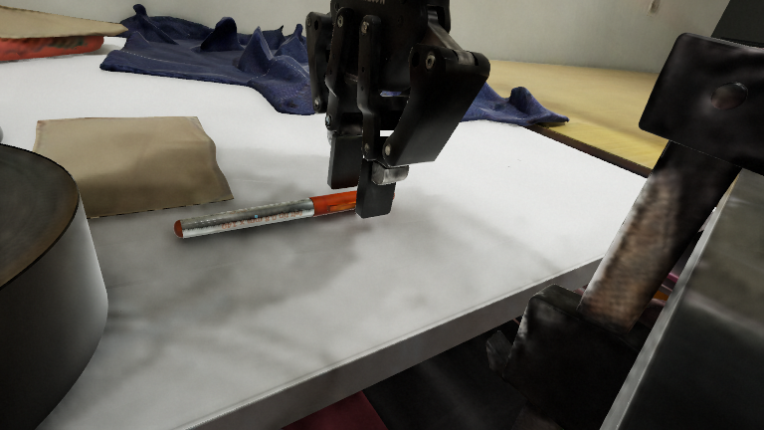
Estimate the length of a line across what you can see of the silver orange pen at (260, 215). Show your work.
Physical span ~ 7.6 cm
Edge pixels: (174, 230), (314, 206)
Span in the image = sqrt((314 - 174)**2 + (230 - 206)**2) = 142 px
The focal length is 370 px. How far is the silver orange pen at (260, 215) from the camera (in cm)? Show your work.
Depth = focal length * physical span / span in the image = 370 * 7.6 / 142 = 19.8 cm
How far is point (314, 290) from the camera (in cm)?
17.9
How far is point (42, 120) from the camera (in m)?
0.29
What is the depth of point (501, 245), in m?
0.24
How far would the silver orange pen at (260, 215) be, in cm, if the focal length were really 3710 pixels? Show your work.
Depth = focal length * physical span / span in the image = 3710 * 7.6 / 142 = 198.6 cm
